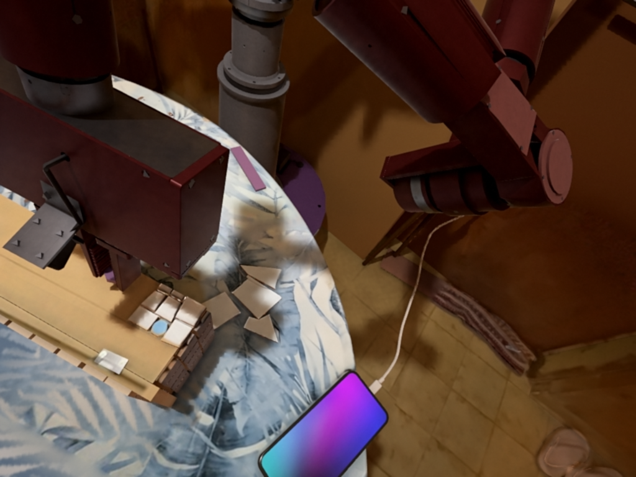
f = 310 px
I'd like to know the distance between the striped floor rug at pixel 525,359 and the white tile at pixel 264,324. Give it in centimetres. Roughly is fine. Just the number. 135
Need depth of the purple rectangular block at pixel 238,151 from the camera. Give it in centimetres. Roughly is fine. Just the number. 56
how much further is point 465,249 than the phone at pixel 345,414 from the cam
Give it in centimetres. Roughly is fine. Just the number. 90
From the camera, how far is point 158,19 in centimetres? Roughly is fine. Just the number. 129
How far off is the striped floor rug at pixel 525,359 from whoever took this picture in centimetres? Roughly is fine. Just the number. 131
